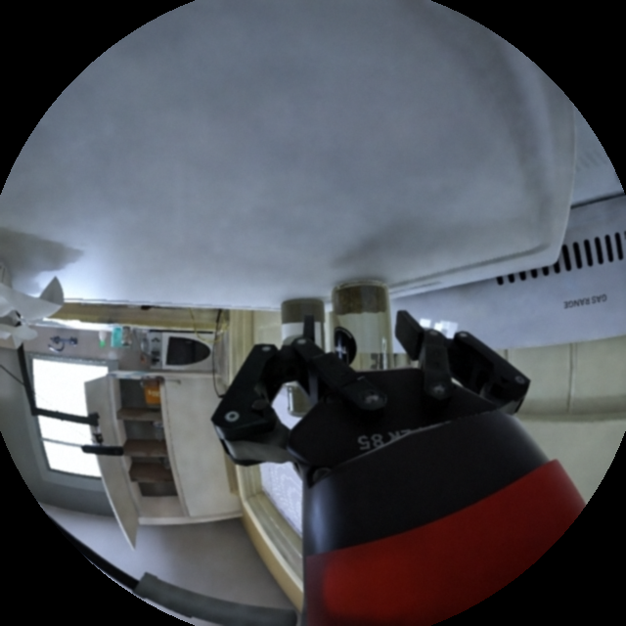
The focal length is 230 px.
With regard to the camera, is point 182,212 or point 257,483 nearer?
point 182,212

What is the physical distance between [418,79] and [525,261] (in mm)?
147

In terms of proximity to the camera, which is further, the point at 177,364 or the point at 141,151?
the point at 177,364

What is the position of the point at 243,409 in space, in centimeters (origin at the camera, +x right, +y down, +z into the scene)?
(-2.5, 3.5, 7.6)

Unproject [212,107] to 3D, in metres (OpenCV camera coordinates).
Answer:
(-0.017, -0.036, 0.026)

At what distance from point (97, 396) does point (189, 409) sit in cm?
66.4

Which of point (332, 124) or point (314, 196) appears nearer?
point (332, 124)

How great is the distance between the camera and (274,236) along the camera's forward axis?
83 millimetres

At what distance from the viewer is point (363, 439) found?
65 millimetres

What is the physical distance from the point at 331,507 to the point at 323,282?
0.443 ft

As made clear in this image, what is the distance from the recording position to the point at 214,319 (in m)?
1.316

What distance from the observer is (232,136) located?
0.034m

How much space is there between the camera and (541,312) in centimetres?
12.3

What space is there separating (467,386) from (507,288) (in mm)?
103

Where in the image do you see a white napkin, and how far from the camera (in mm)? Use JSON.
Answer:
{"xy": [53, 296], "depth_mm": 71}

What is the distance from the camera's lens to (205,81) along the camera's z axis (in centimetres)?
2.0

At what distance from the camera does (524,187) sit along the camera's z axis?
0.133 feet

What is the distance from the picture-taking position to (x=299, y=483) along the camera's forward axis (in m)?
0.758
